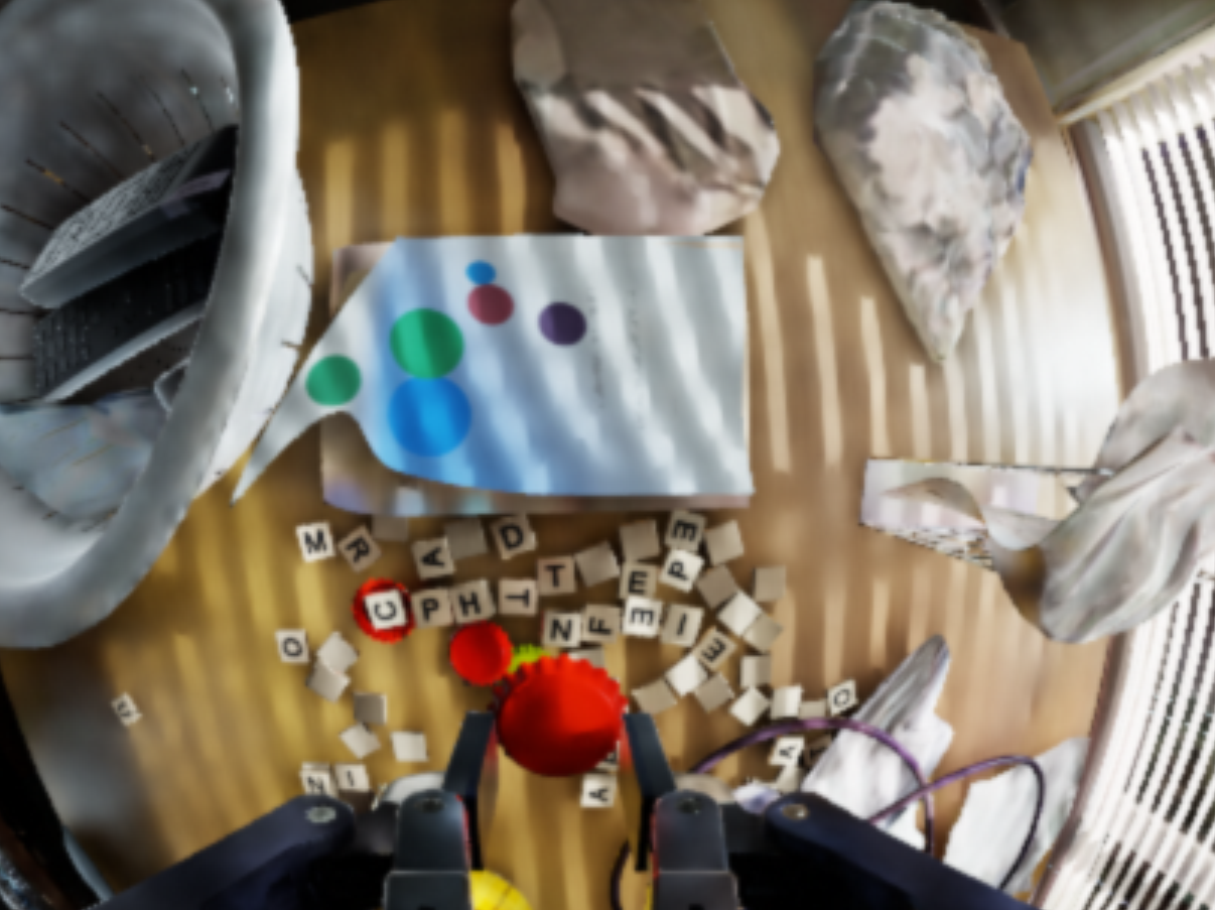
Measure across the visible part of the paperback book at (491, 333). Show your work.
True size ≈ 12.8 cm
Edges: (491, 236), (491, 513)
Apparent size = 513 − 236 = 277 px
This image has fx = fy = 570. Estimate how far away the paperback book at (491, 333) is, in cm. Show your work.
Depth = focal length × true size / apparent size = 570 × 12.8 / 277 = 26.3 cm
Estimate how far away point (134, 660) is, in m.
0.274
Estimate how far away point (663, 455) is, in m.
0.240
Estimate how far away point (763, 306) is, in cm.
27.9
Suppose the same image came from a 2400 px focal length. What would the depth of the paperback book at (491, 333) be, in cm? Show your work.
Depth = focal length × true size / apparent size = 2400 × 12.8 / 277 = 110.9 cm
